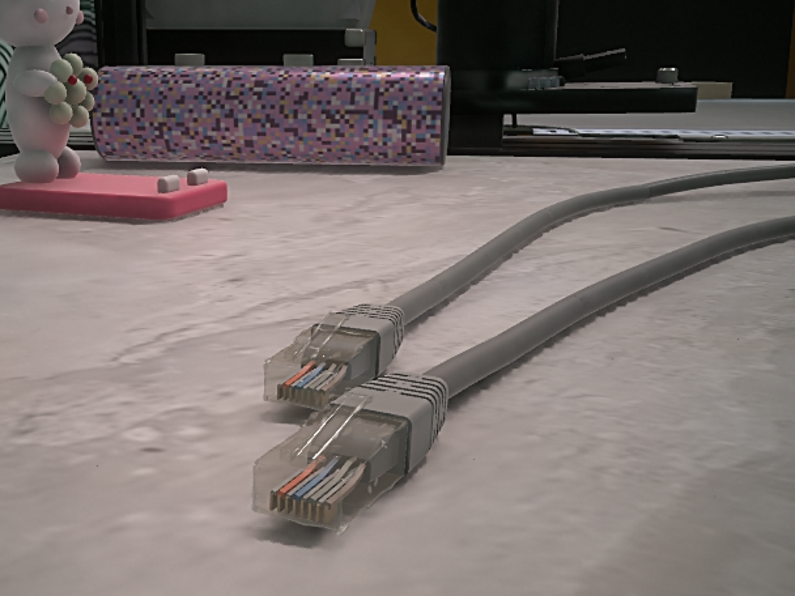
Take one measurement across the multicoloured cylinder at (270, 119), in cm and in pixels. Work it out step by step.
Actual size ≈ 4.3 cm
Endpoints: (270, 66), (270, 163)
Size in pixels = 163 − 66 = 97 px
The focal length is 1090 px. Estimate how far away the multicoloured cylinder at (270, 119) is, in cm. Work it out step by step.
Distance = focal length × actual size / size in pixels = 1090 × 4.3 / 97 = 48.3 cm
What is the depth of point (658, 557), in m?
0.12
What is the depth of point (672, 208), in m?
0.38
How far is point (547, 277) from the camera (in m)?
0.27
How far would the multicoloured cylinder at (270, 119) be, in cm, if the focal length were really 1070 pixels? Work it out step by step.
Distance = focal length × actual size / size in pixels = 1070 × 4.3 / 97 = 47.4 cm
